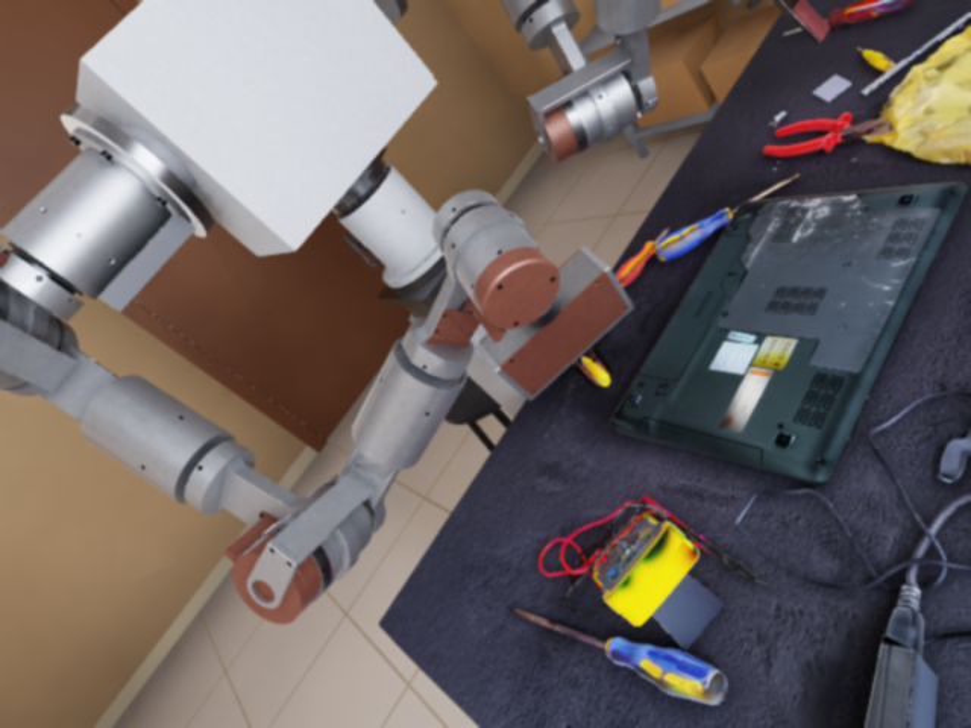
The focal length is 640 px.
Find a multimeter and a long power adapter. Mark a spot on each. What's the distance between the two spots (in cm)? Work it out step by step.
Multimeter: at (659, 566), depth ≈ 46.3 cm
Long power adapter: at (912, 698), depth ≈ 37.2 cm
Gap across the image ≈ 13.2 cm
Depth gap = 46.3 - 37.2 = 9.1 cm
Straight-line distance = √(gap across the image² + depth gap²) = √(13.2² + 9.1²) = 16.0 cm
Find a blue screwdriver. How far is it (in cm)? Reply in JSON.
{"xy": [681, 674], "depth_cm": 47.3}
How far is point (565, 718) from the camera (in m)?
0.543
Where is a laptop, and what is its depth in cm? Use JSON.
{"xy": [766, 390], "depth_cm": 58.8}
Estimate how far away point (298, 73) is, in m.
0.701
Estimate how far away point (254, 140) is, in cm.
68.3
